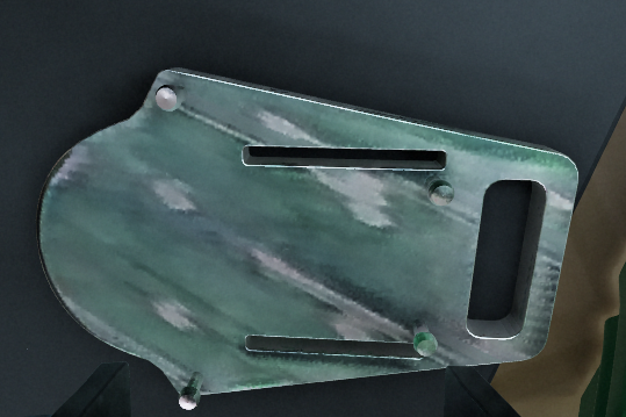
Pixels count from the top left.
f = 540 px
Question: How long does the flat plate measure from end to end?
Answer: roughly 282 mm

